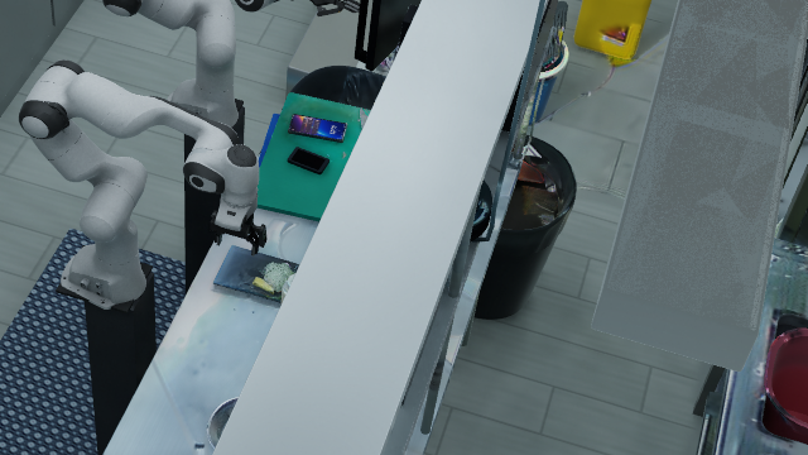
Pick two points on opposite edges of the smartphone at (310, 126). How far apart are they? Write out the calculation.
True size ≈ 16.7 cm
Edge pixels: (290, 123), (345, 133)
Size in pixels = sqrt((345 - 290)^2 + (133 - 123)^2) = 56 px
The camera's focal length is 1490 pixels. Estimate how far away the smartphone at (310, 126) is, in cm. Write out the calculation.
Distance from the camera = focal length * true size / size in pixels = 1490 * 16.7 / 56 = 444.3 cm
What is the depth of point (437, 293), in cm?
280.6
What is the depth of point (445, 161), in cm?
304.4
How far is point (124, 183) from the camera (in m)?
3.701
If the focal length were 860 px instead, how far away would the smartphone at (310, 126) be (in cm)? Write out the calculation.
Distance from the camera = focal length * true size / size in pixels = 860 * 16.7 / 56 = 256.5 cm
